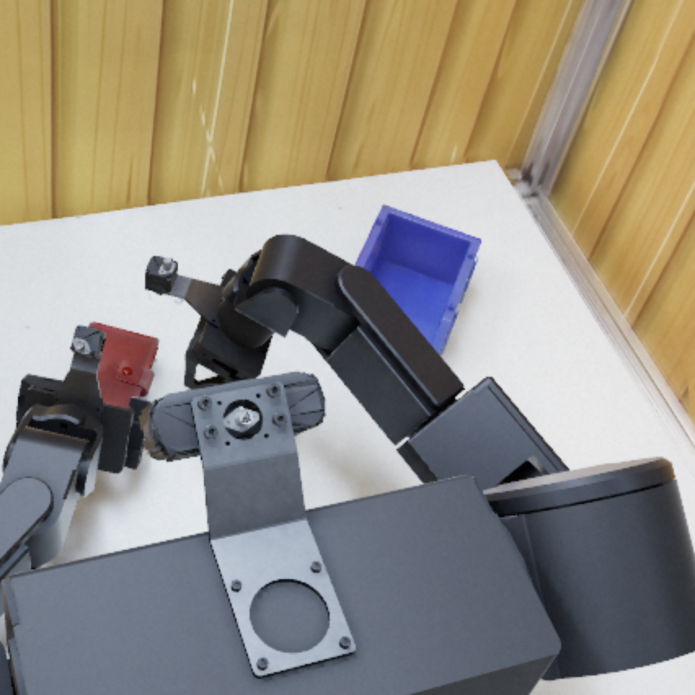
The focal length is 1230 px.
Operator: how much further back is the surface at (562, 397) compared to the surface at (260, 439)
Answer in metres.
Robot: about 0.76 m
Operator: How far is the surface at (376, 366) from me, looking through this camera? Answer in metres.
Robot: about 1.08 m
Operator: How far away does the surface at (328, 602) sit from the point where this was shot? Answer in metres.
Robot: about 0.61 m
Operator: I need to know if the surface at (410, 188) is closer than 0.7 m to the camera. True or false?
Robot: false
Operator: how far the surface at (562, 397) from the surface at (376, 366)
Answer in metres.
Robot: about 0.38 m
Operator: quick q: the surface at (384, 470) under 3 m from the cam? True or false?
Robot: true
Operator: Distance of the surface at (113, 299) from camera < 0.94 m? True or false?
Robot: false
